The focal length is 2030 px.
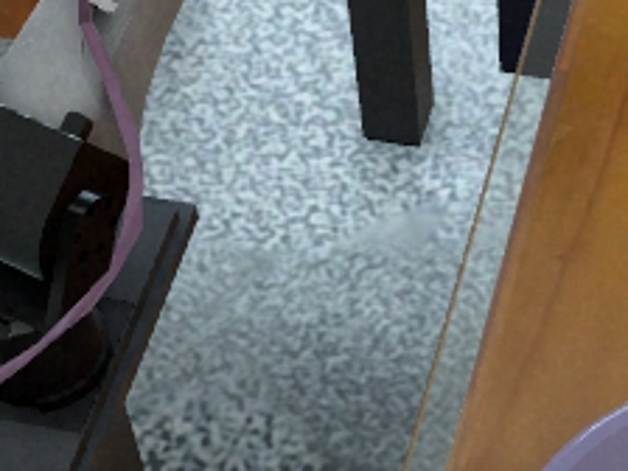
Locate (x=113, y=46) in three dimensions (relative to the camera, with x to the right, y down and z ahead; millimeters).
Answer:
(-91, -87, 938)

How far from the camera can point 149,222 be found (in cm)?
108.3

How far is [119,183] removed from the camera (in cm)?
96.8

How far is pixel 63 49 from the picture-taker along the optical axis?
941mm

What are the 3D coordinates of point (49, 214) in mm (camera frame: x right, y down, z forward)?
(-118, -10, 925)

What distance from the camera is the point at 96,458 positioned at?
1013mm

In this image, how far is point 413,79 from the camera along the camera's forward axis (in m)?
1.714

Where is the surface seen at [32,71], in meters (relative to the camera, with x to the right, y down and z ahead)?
(-0.129, -0.075, 0.945)

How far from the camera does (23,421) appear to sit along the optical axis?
1013 mm

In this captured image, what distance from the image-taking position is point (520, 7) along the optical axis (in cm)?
138.7

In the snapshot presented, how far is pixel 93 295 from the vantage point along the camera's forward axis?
90.5 centimetres

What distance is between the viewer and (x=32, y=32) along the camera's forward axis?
3.119 ft
